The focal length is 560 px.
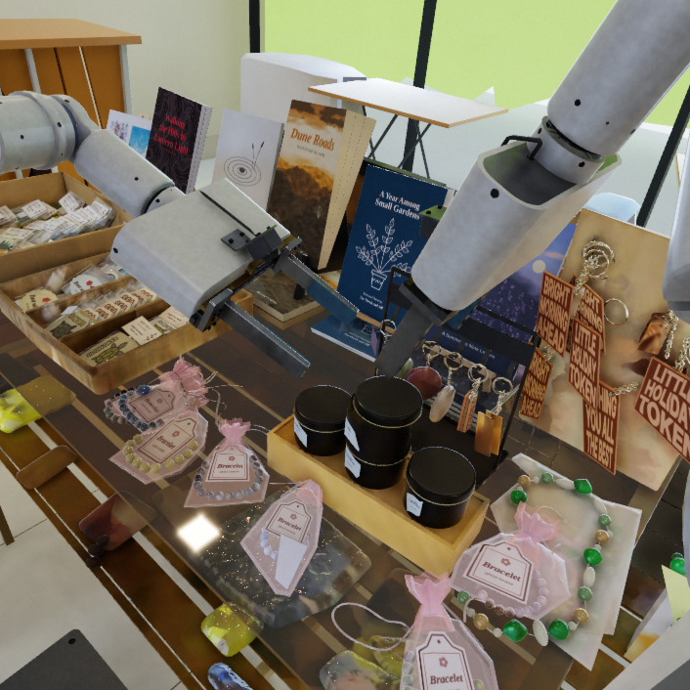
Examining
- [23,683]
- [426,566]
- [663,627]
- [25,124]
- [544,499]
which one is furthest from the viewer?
[23,683]

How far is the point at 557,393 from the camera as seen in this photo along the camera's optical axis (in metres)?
0.701

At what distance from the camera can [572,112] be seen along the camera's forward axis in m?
0.314

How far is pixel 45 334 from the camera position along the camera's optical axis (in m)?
0.750

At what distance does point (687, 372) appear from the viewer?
58.6 cm

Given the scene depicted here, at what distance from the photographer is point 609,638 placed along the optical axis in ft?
2.702

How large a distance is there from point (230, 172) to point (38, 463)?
0.624 metres

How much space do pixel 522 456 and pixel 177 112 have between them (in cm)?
86.0

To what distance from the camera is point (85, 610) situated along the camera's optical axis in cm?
134.0

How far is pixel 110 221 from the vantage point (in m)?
1.056

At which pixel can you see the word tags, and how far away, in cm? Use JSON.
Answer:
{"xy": [581, 335], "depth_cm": 61.8}

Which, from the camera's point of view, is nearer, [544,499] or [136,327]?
[544,499]

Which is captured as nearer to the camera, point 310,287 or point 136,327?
point 310,287

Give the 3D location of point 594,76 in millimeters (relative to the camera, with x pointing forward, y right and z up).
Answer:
(300, 133, 143)

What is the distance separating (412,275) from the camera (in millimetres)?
366

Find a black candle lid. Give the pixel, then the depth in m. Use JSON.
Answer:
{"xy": [374, 401], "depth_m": 0.532}

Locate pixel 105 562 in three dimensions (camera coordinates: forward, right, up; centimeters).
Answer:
(86.7, -37.0, -33.6)

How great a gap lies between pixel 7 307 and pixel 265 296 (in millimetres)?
371

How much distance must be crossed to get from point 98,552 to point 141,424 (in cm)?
33.7

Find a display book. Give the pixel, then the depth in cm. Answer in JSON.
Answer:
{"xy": [344, 139], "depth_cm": 82.0}

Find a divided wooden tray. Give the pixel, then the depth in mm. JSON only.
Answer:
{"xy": [111, 370], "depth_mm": 720}
